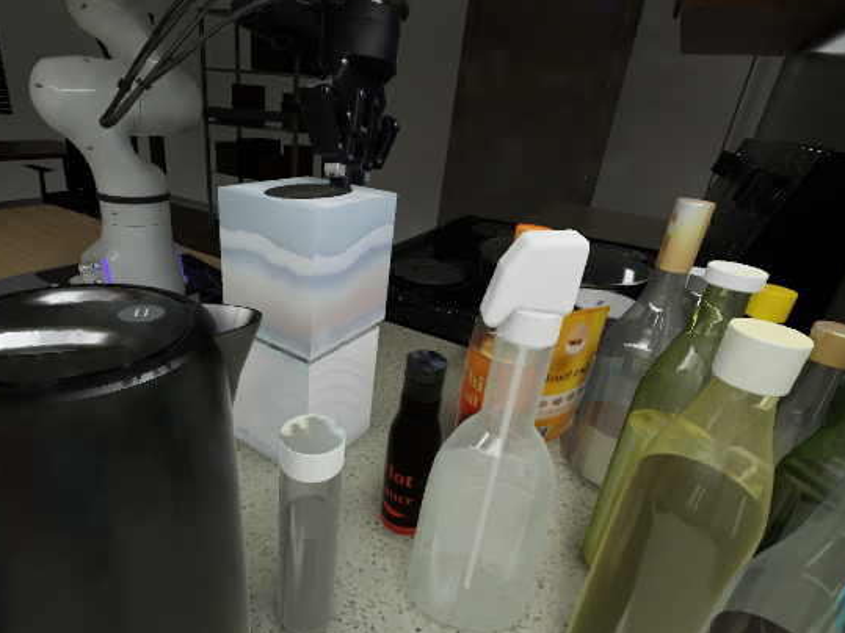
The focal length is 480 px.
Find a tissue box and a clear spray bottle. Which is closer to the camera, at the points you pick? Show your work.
Tissue box: at (312, 279), depth ~ 38.0 cm
Clear spray bottle: at (480, 497), depth ~ 29.7 cm
Compare the depths: 29.7 < 38.0
Closer: clear spray bottle
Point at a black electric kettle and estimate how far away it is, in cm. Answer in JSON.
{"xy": [96, 630], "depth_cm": 19.3}
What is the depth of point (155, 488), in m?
0.19
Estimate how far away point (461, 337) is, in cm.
76.0
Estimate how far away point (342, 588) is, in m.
0.37
